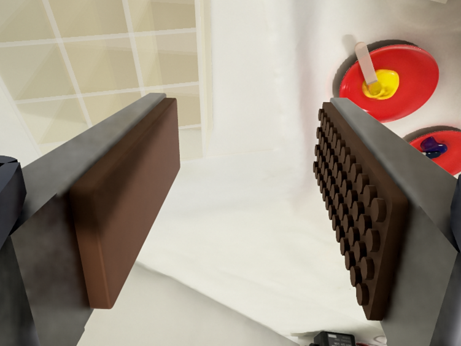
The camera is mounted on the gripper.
1. Relative to where the hand is now, is the yellow tipped stick seen at (x=360, y=47) left or right?
right
2. Relative to where the hand is now, is the spot at (x=446, y=77) left or right?
right
3. Relative to where the hand is now, is the spot at (x=299, y=193) left or right?
right
4. Tell the distance of the fingers tips to the spot at (x=244, y=169). In centimetres, please. Digits only.
18
5. Is moving up or moving down in the wrist cam view what aims the gripper at the yellow tipped stick seen at (x=360, y=47)?
up
6. What forward advance puts the fingertips level with the yellow tipped stick seen at (x=360, y=47)? In centimetres, please. Digits only.
13
